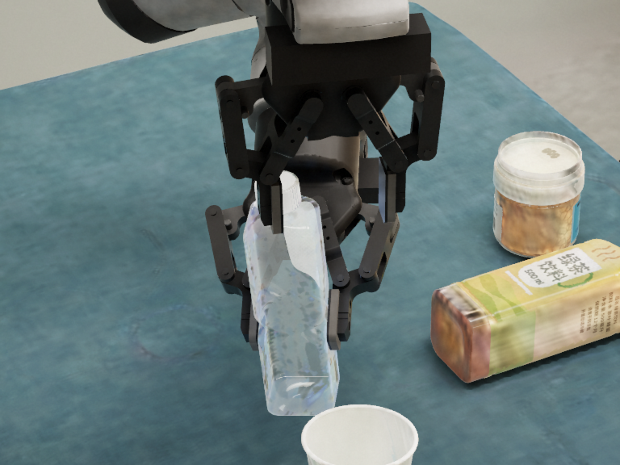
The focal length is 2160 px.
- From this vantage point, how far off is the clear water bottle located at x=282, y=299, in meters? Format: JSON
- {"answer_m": 1.4}
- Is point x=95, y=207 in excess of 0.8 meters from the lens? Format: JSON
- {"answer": true}
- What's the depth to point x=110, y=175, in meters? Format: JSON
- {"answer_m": 1.8}
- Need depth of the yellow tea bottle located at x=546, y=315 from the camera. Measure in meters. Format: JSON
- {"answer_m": 1.6}
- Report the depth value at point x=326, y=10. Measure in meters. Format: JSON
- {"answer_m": 1.2}
